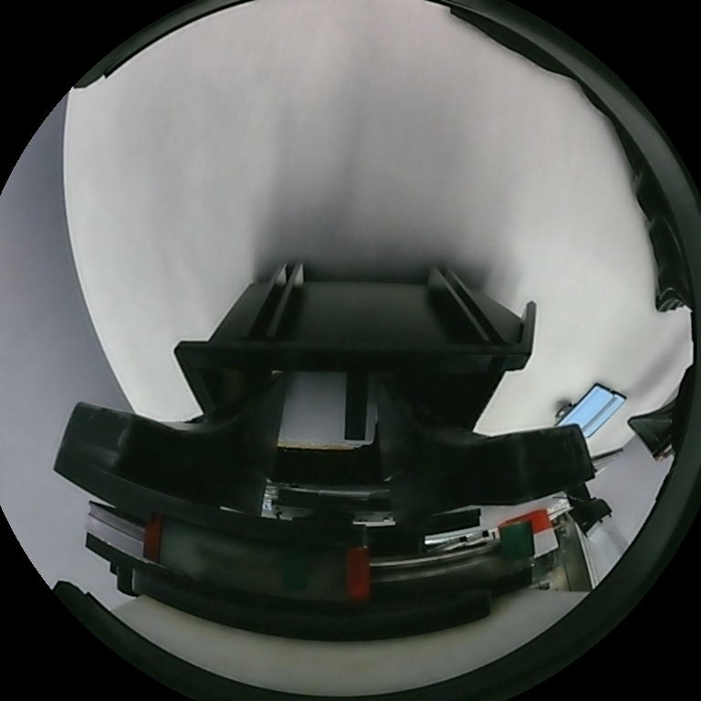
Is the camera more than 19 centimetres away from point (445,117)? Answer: No
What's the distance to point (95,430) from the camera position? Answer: 3.0 centimetres
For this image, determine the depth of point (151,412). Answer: 23.7 centimetres
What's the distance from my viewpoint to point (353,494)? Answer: 36.1 centimetres
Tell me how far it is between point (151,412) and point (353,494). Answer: 30.3 centimetres
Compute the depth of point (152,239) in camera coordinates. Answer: 12.6 centimetres
